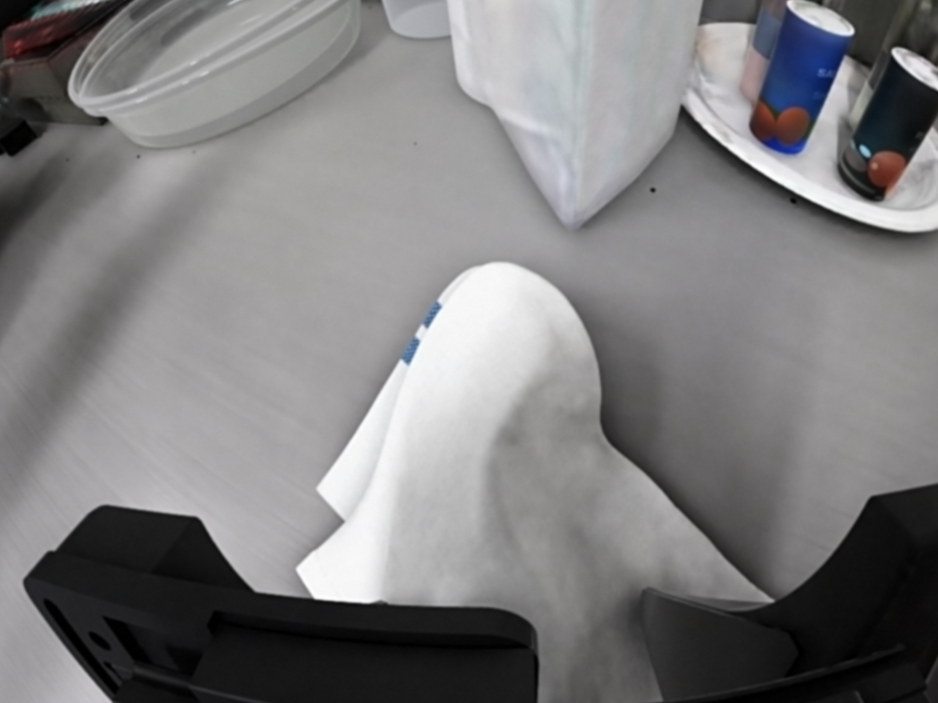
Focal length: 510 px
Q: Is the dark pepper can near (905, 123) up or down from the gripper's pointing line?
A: Up.
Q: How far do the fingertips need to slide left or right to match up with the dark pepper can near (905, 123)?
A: Right: 205 millimetres.
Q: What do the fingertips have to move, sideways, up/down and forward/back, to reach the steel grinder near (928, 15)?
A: Right: 238 millimetres, up: 251 millimetres, forward: 132 millimetres.
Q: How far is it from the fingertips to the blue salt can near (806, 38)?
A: Roughly 290 millimetres.
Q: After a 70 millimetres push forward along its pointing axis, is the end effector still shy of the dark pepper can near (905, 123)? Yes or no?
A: Yes.
